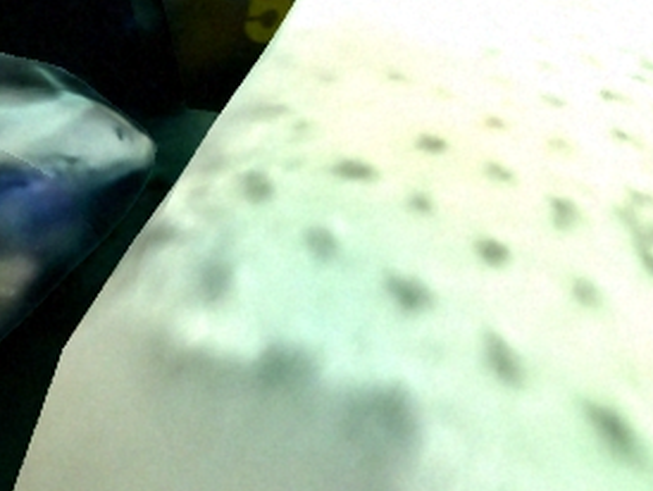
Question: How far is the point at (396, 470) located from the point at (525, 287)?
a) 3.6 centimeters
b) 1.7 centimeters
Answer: a

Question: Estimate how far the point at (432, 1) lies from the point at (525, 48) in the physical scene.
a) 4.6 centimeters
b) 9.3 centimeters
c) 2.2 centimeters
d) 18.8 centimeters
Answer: a

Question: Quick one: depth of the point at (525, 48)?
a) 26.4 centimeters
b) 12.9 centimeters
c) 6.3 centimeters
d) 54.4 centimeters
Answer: b

